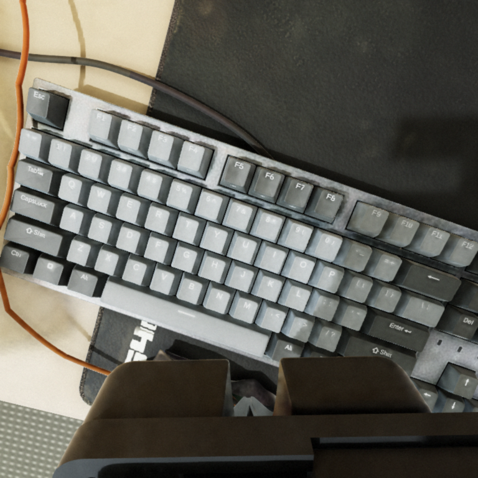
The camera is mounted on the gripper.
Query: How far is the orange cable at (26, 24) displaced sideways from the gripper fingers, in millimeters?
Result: 131 millimeters to the left
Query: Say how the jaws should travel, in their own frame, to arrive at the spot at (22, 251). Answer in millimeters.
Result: 147 millimeters to the left, 51 millimeters up, 72 millimeters forward
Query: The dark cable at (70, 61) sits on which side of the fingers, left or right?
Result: left
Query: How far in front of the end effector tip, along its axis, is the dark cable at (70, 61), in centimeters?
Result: 12.8 centimeters
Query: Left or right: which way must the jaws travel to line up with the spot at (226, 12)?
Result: left
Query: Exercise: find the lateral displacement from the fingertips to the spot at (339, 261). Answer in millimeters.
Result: 59 millimeters to the right
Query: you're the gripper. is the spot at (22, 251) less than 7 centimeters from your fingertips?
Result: no
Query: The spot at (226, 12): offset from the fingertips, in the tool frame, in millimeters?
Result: 12 millimeters to the left, 199 millimeters up, 135 millimeters forward
